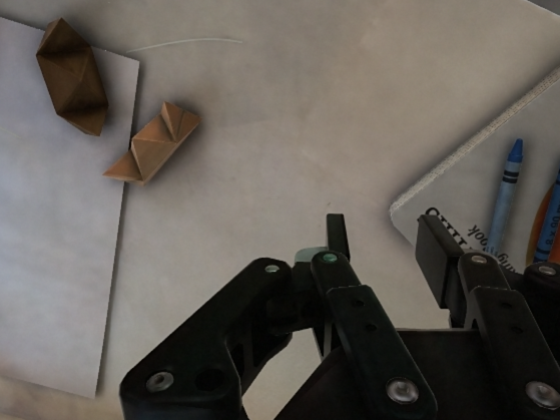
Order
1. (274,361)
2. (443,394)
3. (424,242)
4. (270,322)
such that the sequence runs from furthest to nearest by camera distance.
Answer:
(274,361) > (424,242) > (270,322) > (443,394)

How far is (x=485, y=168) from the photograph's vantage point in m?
0.224

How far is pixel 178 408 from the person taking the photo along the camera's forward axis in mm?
76

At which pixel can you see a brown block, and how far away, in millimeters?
(76, 67), 225 millimeters

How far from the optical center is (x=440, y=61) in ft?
0.715

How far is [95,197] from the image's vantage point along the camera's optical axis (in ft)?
0.897

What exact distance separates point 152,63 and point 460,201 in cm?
20.4

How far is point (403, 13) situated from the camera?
211mm

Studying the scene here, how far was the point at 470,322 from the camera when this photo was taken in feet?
0.331

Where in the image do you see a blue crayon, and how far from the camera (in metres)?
(511, 169), 0.215 metres

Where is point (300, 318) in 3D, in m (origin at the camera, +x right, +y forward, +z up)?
(0.006, 0.122, -0.034)

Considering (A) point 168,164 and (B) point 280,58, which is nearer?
(B) point 280,58

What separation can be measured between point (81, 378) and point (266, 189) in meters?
0.230

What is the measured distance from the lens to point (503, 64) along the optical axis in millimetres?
215

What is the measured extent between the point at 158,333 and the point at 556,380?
0.295 metres

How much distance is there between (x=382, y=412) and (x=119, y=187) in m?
0.241

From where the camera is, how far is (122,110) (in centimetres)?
24.7

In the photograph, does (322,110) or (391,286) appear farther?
(391,286)

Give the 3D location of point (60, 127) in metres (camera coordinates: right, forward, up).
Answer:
(-0.137, 0.256, 0.052)
